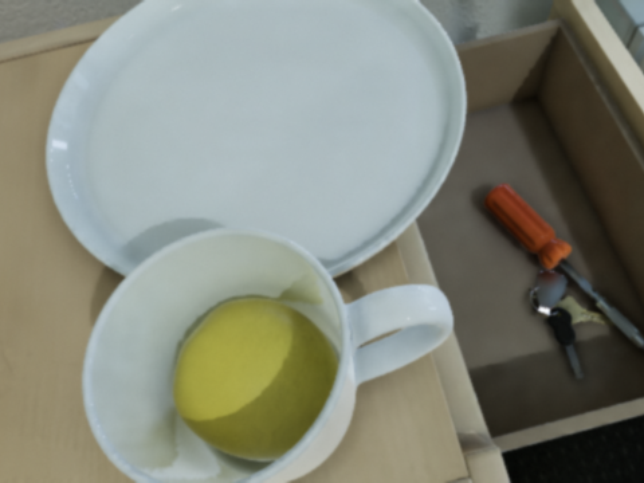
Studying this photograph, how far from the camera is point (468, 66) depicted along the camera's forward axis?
473mm

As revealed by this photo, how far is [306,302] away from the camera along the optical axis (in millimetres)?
235

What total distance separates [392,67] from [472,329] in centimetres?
23.2

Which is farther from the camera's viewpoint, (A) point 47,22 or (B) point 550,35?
(A) point 47,22

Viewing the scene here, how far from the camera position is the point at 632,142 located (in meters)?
0.388

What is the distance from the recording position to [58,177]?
1.071 ft

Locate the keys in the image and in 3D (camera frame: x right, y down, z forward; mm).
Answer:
[550,285], at (201, 38, 438)

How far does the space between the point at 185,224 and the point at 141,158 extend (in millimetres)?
61

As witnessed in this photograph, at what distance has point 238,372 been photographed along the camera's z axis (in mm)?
205

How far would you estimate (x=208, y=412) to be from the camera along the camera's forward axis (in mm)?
205

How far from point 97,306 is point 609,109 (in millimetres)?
404

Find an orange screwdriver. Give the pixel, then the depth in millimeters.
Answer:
[511, 201], 451 millimeters

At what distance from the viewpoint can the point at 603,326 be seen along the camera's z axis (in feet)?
1.381

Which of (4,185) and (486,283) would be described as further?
(486,283)

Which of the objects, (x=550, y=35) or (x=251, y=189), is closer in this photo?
(x=251, y=189)

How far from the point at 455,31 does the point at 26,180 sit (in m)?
0.491

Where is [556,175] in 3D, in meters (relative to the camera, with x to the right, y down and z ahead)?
(0.230, -0.065, 0.488)

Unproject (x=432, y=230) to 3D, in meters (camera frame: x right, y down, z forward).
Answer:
(0.106, -0.011, 0.484)

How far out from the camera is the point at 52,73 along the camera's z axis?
397mm
